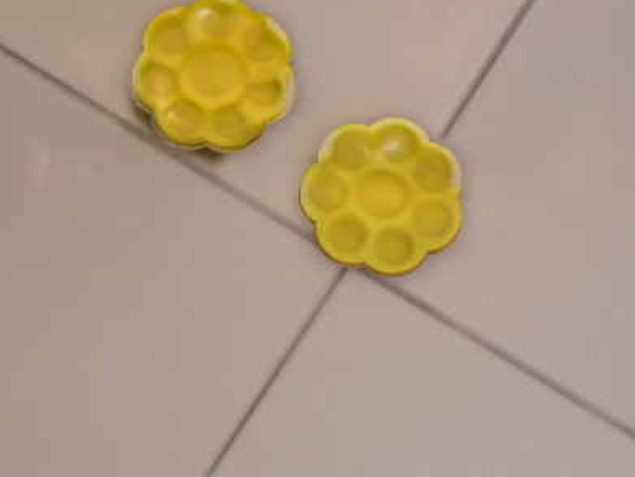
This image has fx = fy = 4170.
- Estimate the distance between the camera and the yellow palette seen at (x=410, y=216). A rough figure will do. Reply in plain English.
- The depth of the yellow palette seen at (x=410, y=216) is 2.3 m.
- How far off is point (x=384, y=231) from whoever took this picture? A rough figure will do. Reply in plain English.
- Looking through the camera, point (x=384, y=231) is about 2.3 m away.
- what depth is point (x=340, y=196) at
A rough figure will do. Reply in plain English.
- The camera is separated from point (x=340, y=196) by 2.3 m.
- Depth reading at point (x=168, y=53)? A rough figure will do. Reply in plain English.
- From the lens, point (x=168, y=53) is about 2.3 m away.
